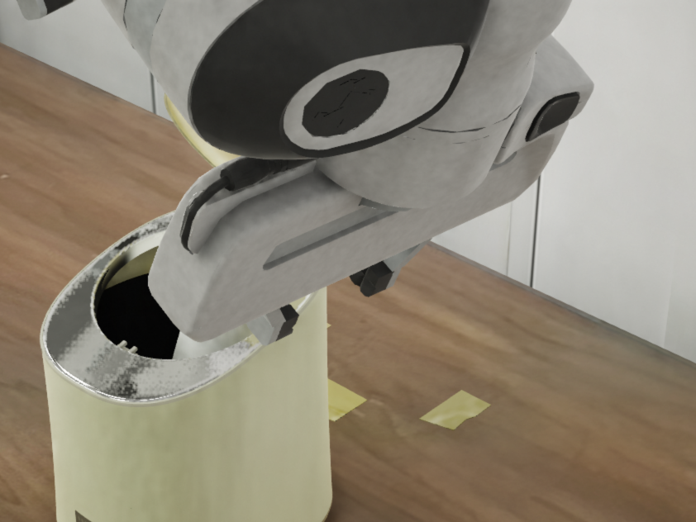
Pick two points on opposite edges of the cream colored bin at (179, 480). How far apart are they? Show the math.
True size ≈ 14.4 cm
Edge pixels: (48, 410), (327, 402)
Size in the image = √((327 - 48)² + (410 - 402)²) = 279 px
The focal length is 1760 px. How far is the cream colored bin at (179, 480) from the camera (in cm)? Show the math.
Distance from the camera = focal length × true size / size in the image = 1760 × 14.4 / 279 = 90.8 cm
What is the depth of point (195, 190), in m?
0.693
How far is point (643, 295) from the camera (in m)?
1.218
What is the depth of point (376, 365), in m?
1.088
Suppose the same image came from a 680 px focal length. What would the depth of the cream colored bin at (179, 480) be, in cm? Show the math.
Distance from the camera = focal length × true size / size in the image = 680 × 14.4 / 279 = 35.1 cm
